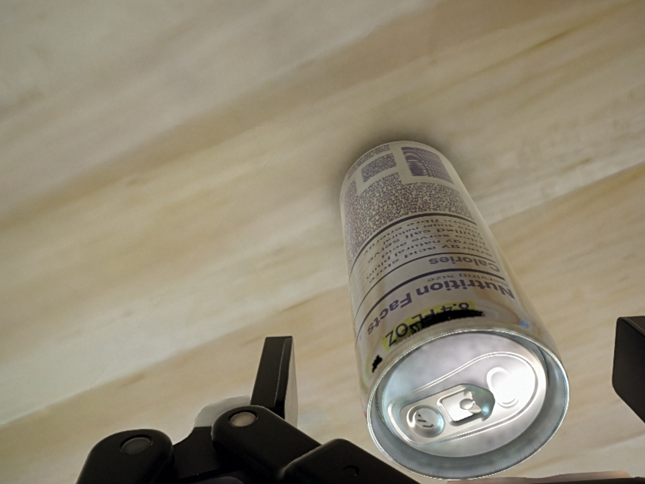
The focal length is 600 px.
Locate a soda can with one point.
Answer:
(441,296)

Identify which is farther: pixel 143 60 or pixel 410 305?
pixel 143 60

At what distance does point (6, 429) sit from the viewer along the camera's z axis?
0.328 m

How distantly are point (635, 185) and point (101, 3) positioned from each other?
0.237 metres

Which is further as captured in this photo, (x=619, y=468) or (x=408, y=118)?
(x=619, y=468)

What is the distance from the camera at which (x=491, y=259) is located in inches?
6.54

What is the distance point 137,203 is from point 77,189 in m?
0.026

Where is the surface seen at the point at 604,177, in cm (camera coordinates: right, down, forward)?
(12.6, -2.9, 26.4)

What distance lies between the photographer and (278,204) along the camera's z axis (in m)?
0.268

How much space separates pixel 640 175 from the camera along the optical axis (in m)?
0.264

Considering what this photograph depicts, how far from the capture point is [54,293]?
288 millimetres

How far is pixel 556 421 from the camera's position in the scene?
151 millimetres

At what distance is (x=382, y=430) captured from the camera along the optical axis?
0.156 m

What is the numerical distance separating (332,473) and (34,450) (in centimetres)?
30.8

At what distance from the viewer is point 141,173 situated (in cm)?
26.0

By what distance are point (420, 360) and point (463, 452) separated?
0.034 meters

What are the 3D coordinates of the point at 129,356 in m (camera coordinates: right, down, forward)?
(-0.098, 0.058, 0.307)

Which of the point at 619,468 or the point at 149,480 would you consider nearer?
the point at 149,480
